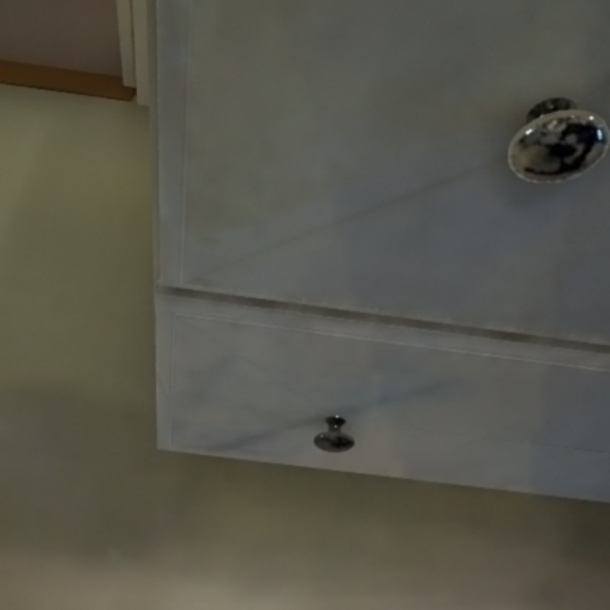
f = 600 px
<question>How far back from the lens is pixel (120,292)?
1. 48.3 centimetres 2. 77.5 centimetres</question>
<answer>2</answer>
<question>depth of pixel (226,469)
1. 112.1 centimetres 2. 68.7 centimetres 3. 182.7 centimetres</question>
<answer>2</answer>
<question>Would pixel (514,3) be farther from the viewpoint than pixel (416,447)?
1. No 2. Yes</question>
<answer>1</answer>
<question>From this vantage point, how far off is pixel (278,342)?
1. 21.7 centimetres 2. 37.3 centimetres</question>
<answer>2</answer>
